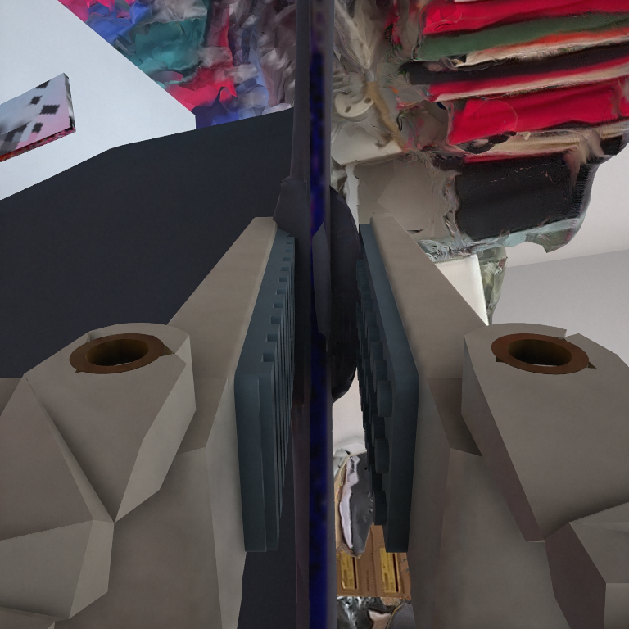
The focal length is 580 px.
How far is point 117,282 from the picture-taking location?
280 millimetres

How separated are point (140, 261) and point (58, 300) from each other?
0.049 m

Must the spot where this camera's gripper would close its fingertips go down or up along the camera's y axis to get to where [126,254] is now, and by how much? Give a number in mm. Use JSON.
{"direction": "up", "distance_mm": 24}

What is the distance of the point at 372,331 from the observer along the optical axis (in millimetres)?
61

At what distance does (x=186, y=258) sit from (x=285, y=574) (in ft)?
0.469

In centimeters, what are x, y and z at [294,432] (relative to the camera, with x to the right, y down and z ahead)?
(-0.3, 1.9, 9.2)

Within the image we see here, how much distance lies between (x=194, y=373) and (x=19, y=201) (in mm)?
333

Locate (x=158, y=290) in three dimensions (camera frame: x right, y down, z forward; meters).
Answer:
(-0.072, -0.011, 0.269)

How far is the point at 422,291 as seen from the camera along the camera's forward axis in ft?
0.210

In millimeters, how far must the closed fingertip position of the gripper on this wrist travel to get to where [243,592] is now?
149

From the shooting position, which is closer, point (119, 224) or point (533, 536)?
point (533, 536)

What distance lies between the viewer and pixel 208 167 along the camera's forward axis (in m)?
0.286

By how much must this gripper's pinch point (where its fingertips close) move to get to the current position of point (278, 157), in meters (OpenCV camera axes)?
(-0.019, -0.067, 0.172)

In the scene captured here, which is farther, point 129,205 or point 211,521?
point 129,205

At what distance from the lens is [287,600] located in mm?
197

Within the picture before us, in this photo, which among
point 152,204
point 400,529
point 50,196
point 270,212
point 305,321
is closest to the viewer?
point 400,529

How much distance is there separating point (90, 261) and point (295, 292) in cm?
23.2

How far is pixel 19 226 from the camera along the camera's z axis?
32.4 cm

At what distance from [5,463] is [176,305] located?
0.237 meters

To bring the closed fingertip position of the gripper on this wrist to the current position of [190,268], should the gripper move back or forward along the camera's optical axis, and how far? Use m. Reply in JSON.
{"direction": "forward", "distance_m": 0.167}

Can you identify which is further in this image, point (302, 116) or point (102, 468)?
point (302, 116)

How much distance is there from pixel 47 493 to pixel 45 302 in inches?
11.61

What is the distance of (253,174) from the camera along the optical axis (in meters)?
0.273

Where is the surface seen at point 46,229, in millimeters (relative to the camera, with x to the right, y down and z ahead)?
(-144, -46, 314)

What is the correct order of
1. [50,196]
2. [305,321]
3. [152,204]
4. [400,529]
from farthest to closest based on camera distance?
[50,196], [152,204], [305,321], [400,529]

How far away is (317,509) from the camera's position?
81 mm

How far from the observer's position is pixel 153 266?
0.903ft
